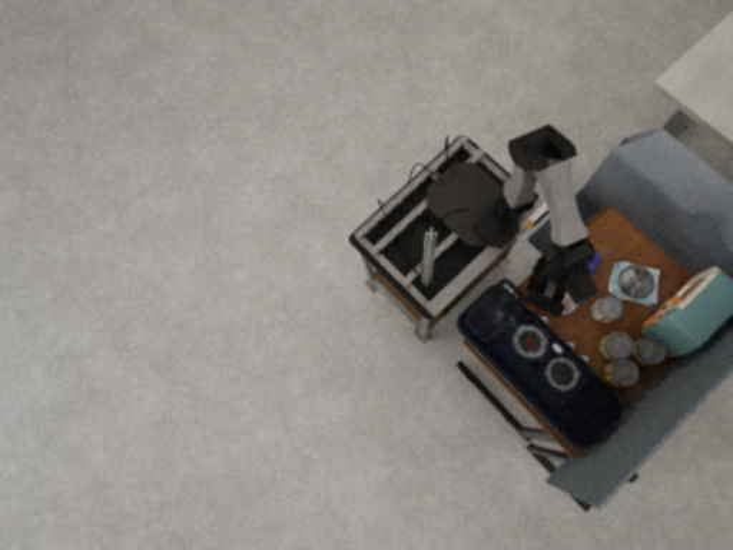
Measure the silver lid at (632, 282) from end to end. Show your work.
Physical size ≈ 9.9 cm
Edges: (617, 282), (654, 282)
Size in the image = 654 - 617 = 37 px
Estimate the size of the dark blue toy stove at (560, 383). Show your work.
Physical size ≈ 46.2 cm
Edges: (476, 299), (608, 431)
Size in the image = sqrt((608 - 476)^2 + (431 - 299)^2) = 187 px
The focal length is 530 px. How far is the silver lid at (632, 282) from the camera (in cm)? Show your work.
Distance = focal length * physical size / size in the image = 530 * 9.9 / 37 = 141.8 cm
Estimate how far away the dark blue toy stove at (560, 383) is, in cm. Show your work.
Distance = focal length * physical size / size in the image = 530 * 46.2 / 187 = 130.9 cm
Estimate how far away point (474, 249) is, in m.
1.574
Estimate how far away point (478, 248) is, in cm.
157.4
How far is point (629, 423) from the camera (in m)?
1.310
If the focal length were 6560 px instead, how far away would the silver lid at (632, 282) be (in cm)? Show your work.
Distance = focal length * physical size / size in the image = 6560 * 9.9 / 37 = 1755.2 cm
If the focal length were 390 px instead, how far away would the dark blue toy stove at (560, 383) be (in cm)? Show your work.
Distance = focal length * physical size / size in the image = 390 * 46.2 / 187 = 96.4 cm
